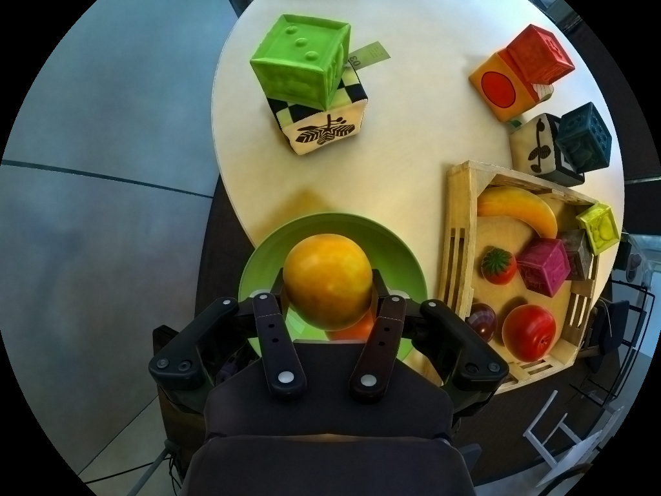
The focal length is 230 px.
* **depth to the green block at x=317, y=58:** 11 centimeters.
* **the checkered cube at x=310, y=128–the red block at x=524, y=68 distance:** 26 centimeters.
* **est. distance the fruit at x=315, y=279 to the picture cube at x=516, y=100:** 31 centimeters.
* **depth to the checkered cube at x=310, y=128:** 18 centimeters.
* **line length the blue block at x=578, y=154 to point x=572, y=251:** 13 centimeters.
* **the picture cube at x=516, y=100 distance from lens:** 18 centimeters.
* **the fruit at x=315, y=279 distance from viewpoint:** 12 centimeters.
